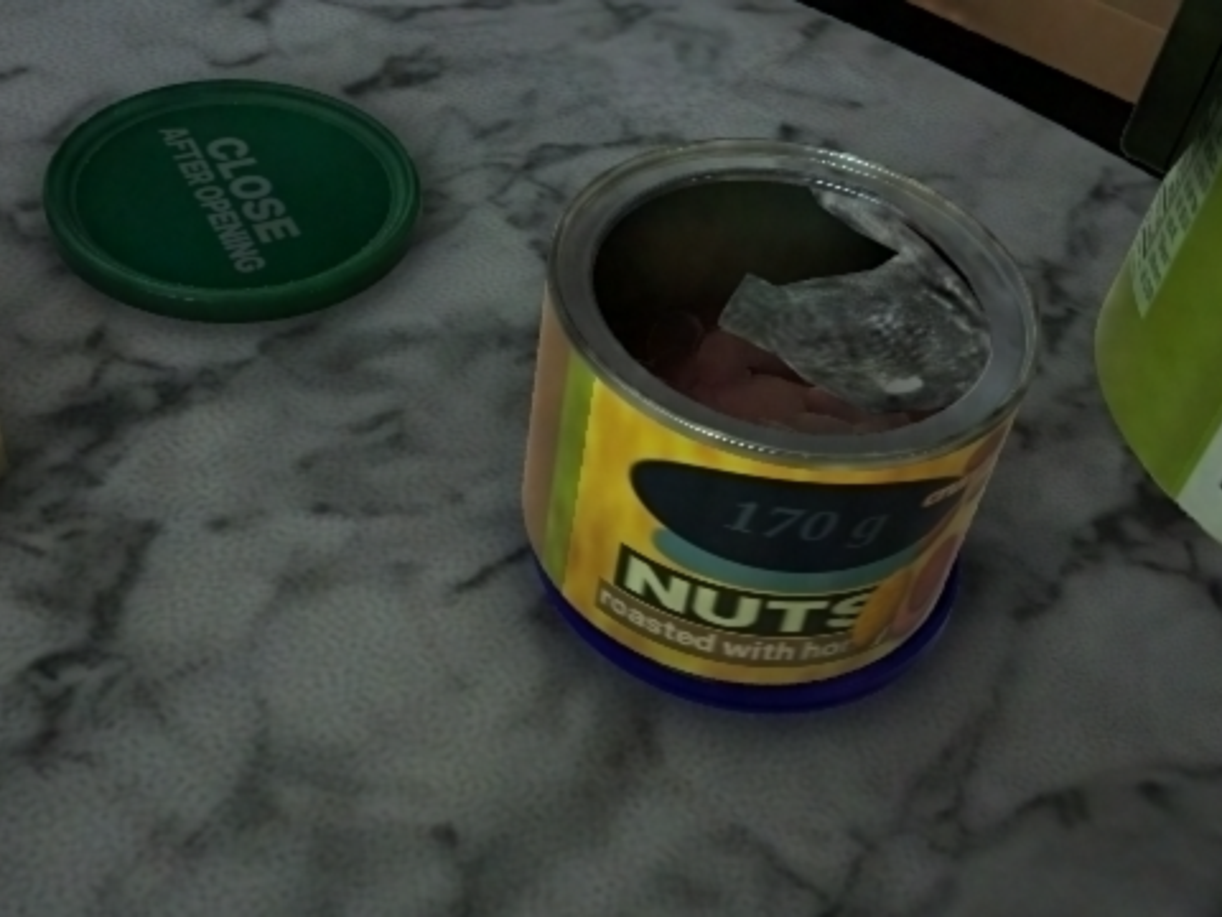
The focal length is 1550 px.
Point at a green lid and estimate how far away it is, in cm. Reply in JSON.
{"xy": [299, 179], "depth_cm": 37.3}
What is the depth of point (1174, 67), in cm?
18.1
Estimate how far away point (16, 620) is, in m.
0.28
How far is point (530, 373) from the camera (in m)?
0.34
